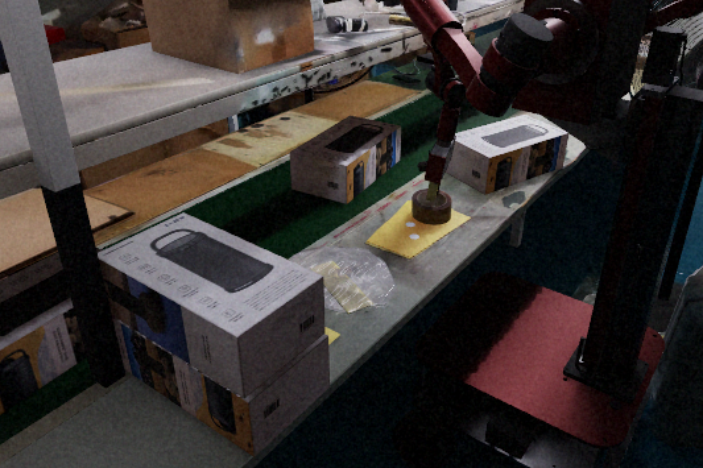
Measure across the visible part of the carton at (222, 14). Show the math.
Physical span ~ 36.5 cm
Opposite edges: (146, 24), (311, 4)
Span in the image = sqrt((311 - 146)**2 + (24 - 4)**2) = 166 px
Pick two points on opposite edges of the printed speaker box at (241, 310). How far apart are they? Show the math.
Physical span ~ 37.9 cm
Opposite edges: (126, 238), (304, 350)
Span in the image = sqrt((304 - 126)**2 + (350 - 238)**2) = 210 px
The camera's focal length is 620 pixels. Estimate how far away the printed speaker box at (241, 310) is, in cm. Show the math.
Distance = focal length * physical span / span in the image = 620 * 37.9 / 210 = 111.9 cm
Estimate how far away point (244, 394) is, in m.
0.938
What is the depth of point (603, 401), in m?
1.608
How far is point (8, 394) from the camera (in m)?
1.069
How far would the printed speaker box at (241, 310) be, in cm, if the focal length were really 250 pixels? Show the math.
Distance = focal length * physical span / span in the image = 250 * 37.9 / 210 = 45.1 cm
